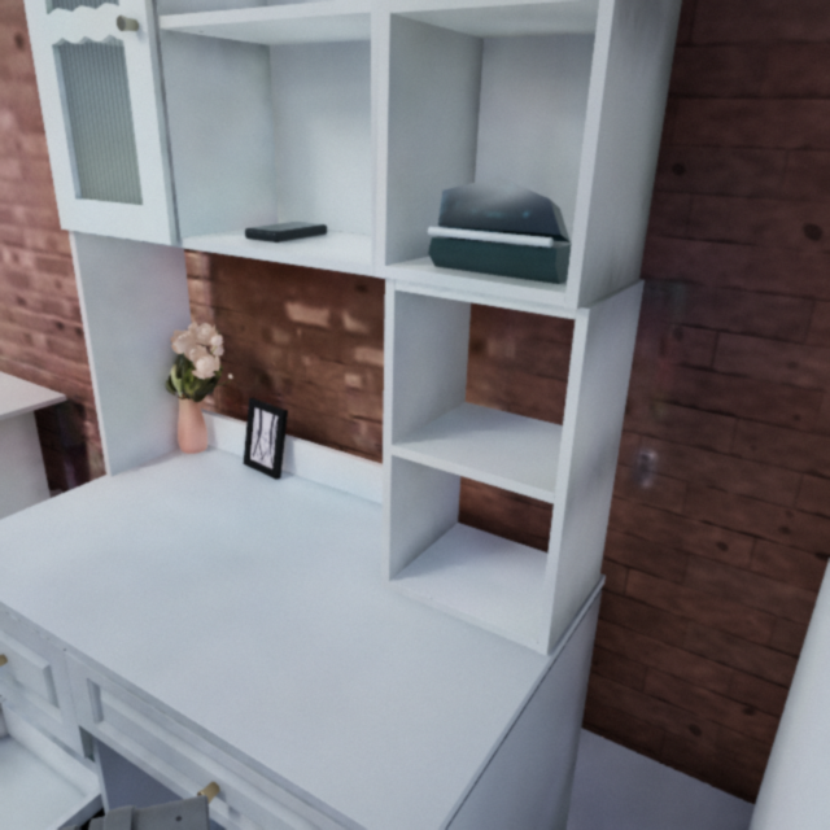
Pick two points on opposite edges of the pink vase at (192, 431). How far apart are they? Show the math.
True span: about 12.6 cm
Opposite edges: (192, 399), (192, 453)
Span in the image = 453 - 399 = 54 px
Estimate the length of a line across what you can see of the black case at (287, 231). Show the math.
True span: about 14.0 cm
Opposite edges: (246, 237), (326, 226)
Span in the image = sqrt((326 - 246)^2 + (237 - 226)^2) = 81 px
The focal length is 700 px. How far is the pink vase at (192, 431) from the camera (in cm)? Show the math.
Depth = focal length * true span / span in the image = 700 * 12.6 / 54 = 163.3 cm
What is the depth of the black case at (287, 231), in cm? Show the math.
Depth = focal length * true span / span in the image = 700 * 14.0 / 81 = 121.0 cm
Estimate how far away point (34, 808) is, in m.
1.23
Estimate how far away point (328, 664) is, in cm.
98.0
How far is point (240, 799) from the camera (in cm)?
88.0
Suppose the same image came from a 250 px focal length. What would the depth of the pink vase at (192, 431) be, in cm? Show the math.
Depth = focal length * true span / span in the image = 250 * 12.6 / 54 = 58.3 cm
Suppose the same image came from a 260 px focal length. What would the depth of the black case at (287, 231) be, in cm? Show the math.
Depth = focal length * true span / span in the image = 260 * 14.0 / 81 = 44.9 cm
